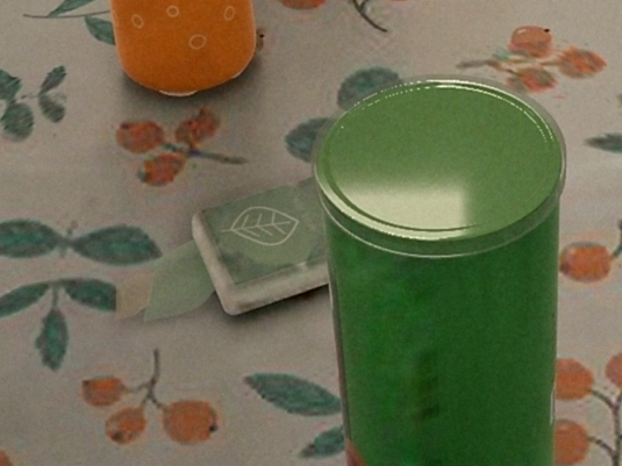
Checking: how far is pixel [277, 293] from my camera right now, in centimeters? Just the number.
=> 72.8
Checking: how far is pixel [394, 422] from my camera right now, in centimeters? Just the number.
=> 53.3
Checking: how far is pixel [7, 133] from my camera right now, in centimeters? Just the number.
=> 83.0
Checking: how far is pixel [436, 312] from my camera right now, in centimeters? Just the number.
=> 49.6
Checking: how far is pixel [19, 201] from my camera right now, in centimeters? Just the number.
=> 79.5
